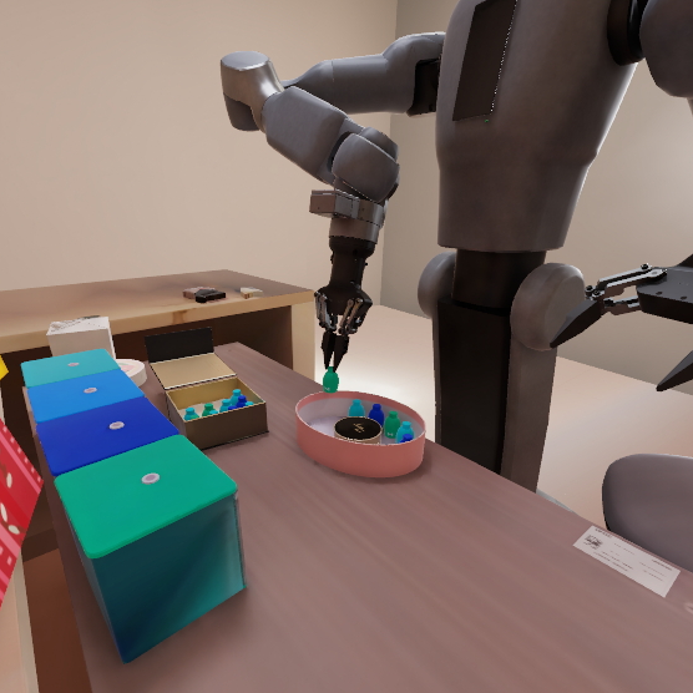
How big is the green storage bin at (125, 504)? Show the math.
Physical size ~ 16.5 cm
Edges: (133, 449), (193, 620)
Size in pixels = sqrt((193 - 133)**2 + (620 - 449)**2) = 181 px
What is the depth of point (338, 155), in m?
0.57
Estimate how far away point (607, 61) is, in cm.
51.9
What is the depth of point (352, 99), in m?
0.75
